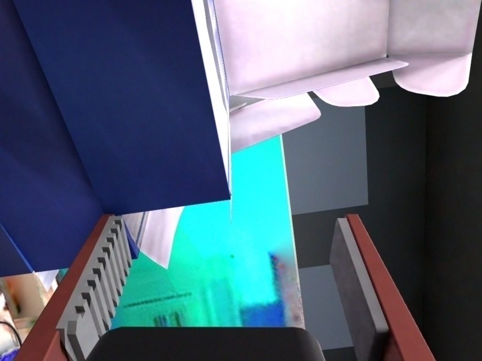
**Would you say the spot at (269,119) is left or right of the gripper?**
Right

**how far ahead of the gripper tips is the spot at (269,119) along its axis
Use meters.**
0.13 meters

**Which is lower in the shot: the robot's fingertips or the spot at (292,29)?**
The robot's fingertips

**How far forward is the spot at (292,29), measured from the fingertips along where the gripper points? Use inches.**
5 inches

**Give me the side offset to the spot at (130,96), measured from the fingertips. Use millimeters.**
Left: 27 millimeters

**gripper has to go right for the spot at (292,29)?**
Yes

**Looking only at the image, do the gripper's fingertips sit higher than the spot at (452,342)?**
Yes

